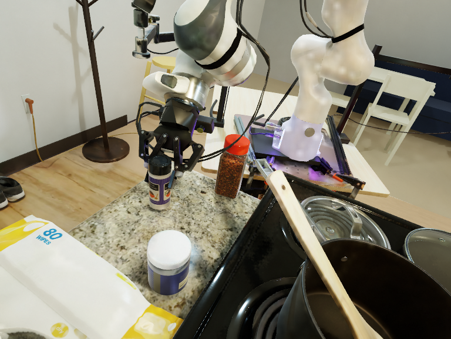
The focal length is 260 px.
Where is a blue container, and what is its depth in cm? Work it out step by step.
Location: (176, 284)
Edge pixels: (148, 276), (188, 276)
Apparent span = 188 - 148 = 40 px
Real span ~ 6.2 cm
Distance = focal length * real span / apparent span = 260 * 6.2 / 40 = 40.3 cm
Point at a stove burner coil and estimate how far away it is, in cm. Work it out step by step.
Location: (258, 329)
Edge pixels: (251, 335), (280, 290)
Apparent span = sqrt((280 - 251)**2 + (335 - 290)**2) = 54 px
Real span ~ 7.4 cm
Distance = focal length * real span / apparent span = 260 * 7.4 / 54 = 35.6 cm
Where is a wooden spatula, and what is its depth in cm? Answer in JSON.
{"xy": [341, 300], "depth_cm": 28.8}
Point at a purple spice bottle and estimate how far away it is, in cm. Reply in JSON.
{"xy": [162, 198], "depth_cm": 53.8}
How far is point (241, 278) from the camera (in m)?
0.402
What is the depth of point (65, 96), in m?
1.943
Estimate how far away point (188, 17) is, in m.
0.415
